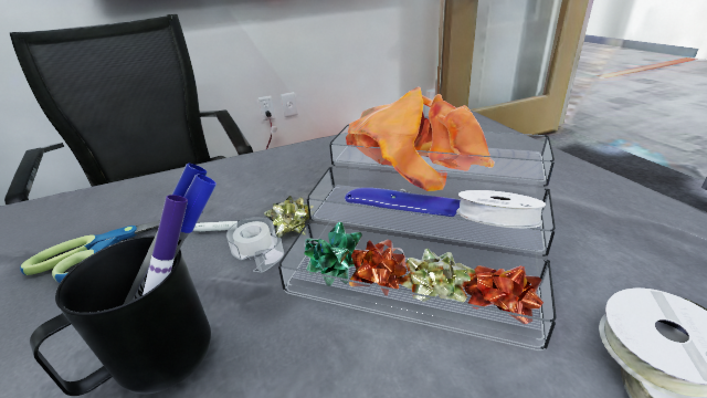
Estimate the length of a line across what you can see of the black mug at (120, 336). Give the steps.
True span ~ 11.4 cm
Edges: (89, 256), (142, 393)
Span in the image = sqrt((142 - 89)**2 + (393 - 256)**2) = 147 px
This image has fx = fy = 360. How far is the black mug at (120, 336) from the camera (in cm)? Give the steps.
Depth = focal length * true span / span in the image = 360 * 11.4 / 147 = 27.9 cm
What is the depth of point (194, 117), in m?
1.242
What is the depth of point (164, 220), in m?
0.249
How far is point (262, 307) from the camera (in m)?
0.367
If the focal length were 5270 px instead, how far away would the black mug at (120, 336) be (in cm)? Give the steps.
Depth = focal length * true span / span in the image = 5270 * 11.4 / 147 = 408.7 cm
